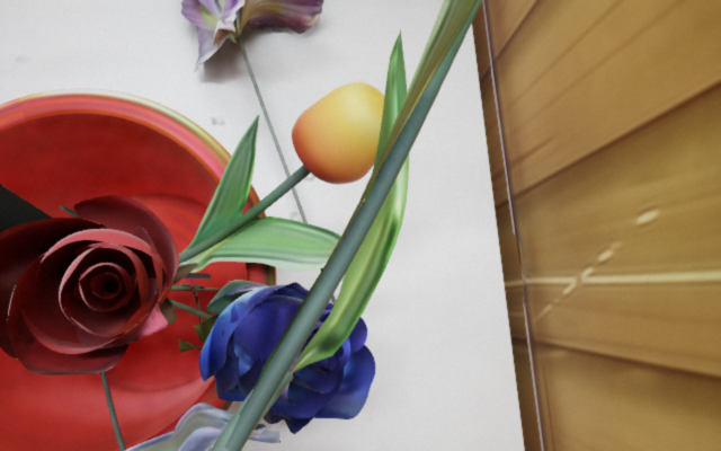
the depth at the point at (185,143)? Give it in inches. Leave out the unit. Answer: 12.1
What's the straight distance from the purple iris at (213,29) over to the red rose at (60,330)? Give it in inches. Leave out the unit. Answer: 12.0
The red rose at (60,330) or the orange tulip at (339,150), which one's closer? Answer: red rose
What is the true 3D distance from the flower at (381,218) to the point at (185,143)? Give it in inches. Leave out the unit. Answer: 8.1
